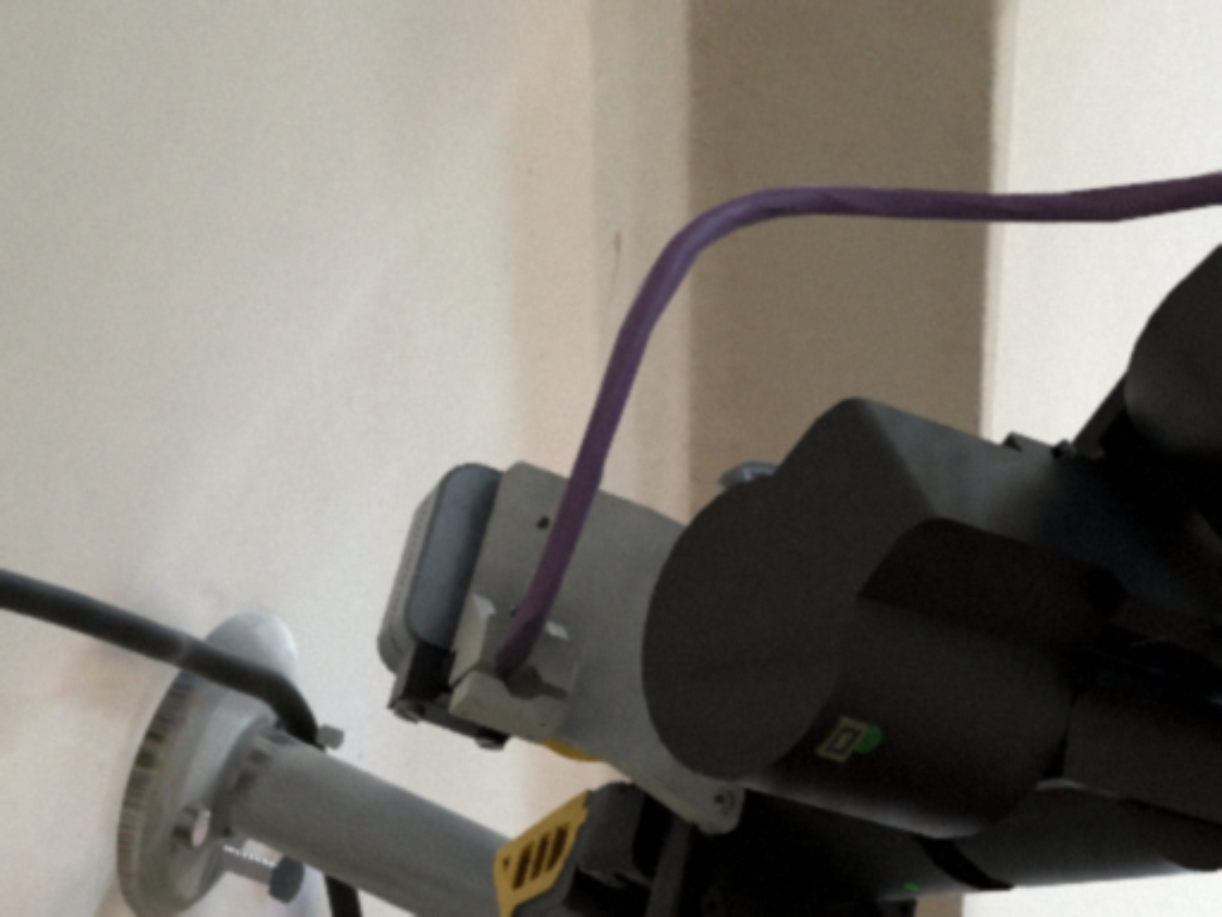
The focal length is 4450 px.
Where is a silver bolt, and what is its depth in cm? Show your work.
Location: (192, 827)
Endpoints: (183, 850), (199, 802)
Span in pixels = √((199 − 183)² + (850 − 802)²) = 51 px
Real span ≈ 1.2 cm
Depth = focal length × real span ÷ span in pixels = 4450 × 1.2 ÷ 51 = 104.7 cm
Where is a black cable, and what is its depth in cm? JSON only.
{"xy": [194, 657], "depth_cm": 98.0}
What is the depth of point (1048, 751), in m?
0.822
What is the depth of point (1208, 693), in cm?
84.7
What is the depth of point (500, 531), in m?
0.893
